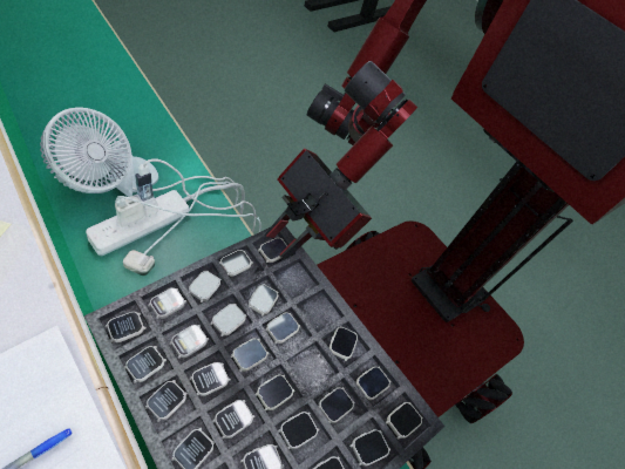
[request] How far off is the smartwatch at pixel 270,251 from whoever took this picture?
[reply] 0.795 metres.
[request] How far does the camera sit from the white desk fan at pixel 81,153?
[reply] 0.804 metres.
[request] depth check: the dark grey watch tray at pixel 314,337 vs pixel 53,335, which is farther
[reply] The dark grey watch tray at pixel 314,337.
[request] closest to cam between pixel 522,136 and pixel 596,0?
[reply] Pixel 596,0.
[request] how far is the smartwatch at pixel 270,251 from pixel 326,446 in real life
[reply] 0.327 metres.
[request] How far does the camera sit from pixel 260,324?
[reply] 0.712 metres.
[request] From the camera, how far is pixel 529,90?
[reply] 0.667 metres.
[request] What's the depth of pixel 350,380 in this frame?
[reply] 0.689 metres.
